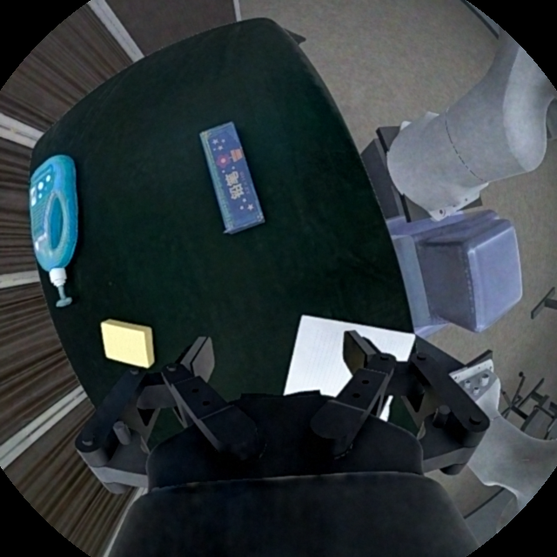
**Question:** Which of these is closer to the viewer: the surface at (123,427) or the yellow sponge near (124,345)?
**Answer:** The surface at (123,427).

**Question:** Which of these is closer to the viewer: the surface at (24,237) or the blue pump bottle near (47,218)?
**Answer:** The blue pump bottle near (47,218).

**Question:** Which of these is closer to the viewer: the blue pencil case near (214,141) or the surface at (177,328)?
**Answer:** The blue pencil case near (214,141).

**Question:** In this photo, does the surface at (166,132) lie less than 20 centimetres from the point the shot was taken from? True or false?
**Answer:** False.

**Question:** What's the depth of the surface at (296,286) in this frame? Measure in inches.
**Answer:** 13.6 inches.

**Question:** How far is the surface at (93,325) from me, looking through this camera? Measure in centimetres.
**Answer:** 34.7 centimetres.

